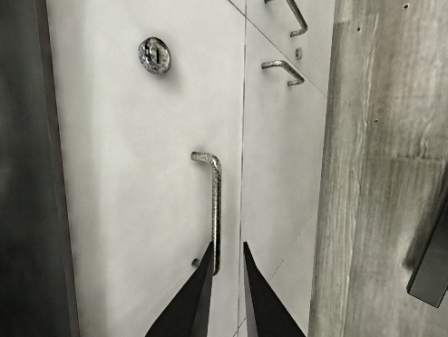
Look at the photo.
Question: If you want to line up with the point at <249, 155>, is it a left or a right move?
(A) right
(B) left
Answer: A

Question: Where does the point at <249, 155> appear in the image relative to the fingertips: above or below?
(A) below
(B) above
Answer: B

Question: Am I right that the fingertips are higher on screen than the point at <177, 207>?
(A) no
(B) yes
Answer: A

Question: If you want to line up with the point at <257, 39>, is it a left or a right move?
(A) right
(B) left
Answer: A

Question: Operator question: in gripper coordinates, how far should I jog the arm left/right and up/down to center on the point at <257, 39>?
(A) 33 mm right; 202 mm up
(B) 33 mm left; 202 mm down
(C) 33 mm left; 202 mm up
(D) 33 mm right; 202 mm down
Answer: A

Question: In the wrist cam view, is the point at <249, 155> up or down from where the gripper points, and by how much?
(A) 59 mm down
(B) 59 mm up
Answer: B

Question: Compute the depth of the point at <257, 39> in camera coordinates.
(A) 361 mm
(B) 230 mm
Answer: B

